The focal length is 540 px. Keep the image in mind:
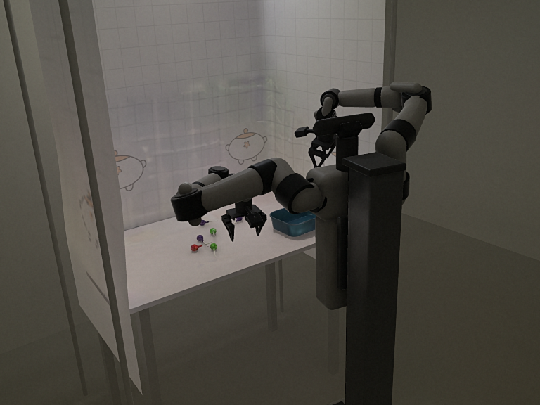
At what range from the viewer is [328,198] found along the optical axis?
1.438m

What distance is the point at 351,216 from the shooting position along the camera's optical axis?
140.7 cm

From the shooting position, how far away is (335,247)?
148.9 cm

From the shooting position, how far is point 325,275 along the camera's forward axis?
1530mm

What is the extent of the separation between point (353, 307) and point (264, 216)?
1.461ft

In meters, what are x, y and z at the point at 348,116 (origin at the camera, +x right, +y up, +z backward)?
(0.209, 0.230, -1.439)

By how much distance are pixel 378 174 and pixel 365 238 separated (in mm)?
171

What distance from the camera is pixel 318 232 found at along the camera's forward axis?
1.519 metres

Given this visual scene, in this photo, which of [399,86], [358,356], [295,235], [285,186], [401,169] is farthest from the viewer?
[295,235]

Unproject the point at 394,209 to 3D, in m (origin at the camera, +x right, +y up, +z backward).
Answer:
(0.314, -0.019, -1.357)

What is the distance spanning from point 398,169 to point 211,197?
1.558ft

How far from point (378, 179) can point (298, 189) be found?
21.1cm

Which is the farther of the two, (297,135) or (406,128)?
(297,135)

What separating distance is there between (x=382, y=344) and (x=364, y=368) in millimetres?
85

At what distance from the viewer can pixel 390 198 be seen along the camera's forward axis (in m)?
1.340

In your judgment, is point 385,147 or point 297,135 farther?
point 297,135

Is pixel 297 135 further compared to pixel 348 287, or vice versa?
pixel 297 135

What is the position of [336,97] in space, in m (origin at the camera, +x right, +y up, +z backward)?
(0.216, 0.342, -1.755)

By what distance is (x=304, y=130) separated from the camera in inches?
73.83

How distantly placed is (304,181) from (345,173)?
11.8 centimetres

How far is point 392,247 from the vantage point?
139.4 cm

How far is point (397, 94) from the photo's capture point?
166.8 centimetres

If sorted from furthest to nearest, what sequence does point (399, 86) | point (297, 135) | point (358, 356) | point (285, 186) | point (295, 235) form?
point (295, 235) > point (297, 135) > point (399, 86) > point (358, 356) > point (285, 186)
